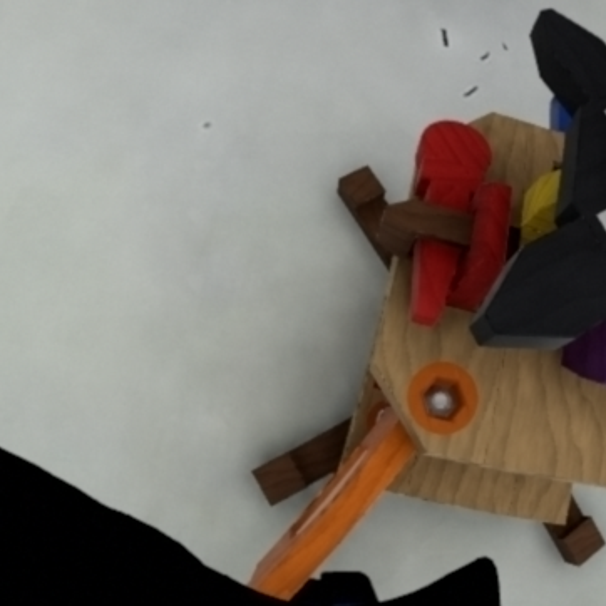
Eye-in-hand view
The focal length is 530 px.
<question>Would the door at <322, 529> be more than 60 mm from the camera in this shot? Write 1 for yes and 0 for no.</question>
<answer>1</answer>
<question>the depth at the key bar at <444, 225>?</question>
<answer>approximately 99 mm</answer>
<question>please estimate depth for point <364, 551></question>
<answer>approximately 175 mm</answer>
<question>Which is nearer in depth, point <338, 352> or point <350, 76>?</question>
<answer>point <338, 352></answer>
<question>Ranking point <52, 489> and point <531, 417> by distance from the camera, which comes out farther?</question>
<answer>point <531, 417></answer>
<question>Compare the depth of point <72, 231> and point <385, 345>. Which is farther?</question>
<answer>point <72, 231></answer>
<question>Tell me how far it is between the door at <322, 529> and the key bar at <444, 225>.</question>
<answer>approximately 67 mm</answer>
